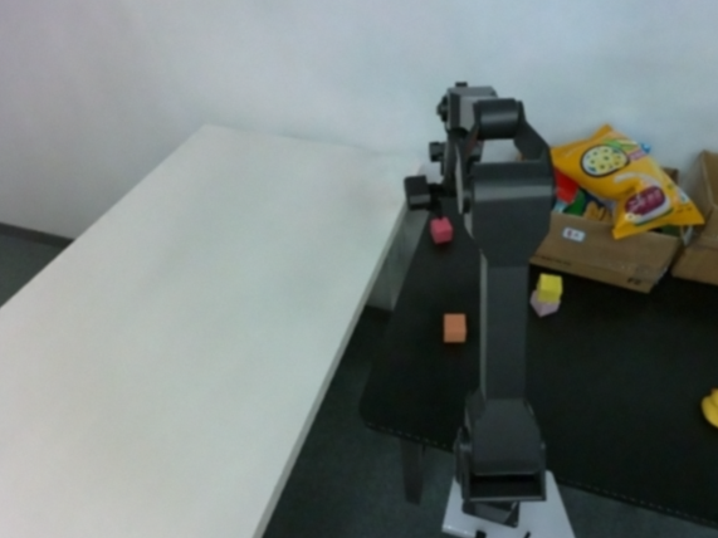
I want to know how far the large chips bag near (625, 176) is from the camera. 65.4 centimeters
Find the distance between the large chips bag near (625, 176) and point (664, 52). 22.8 centimeters
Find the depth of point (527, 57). 74.6 centimeters
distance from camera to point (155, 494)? 59.9 centimeters
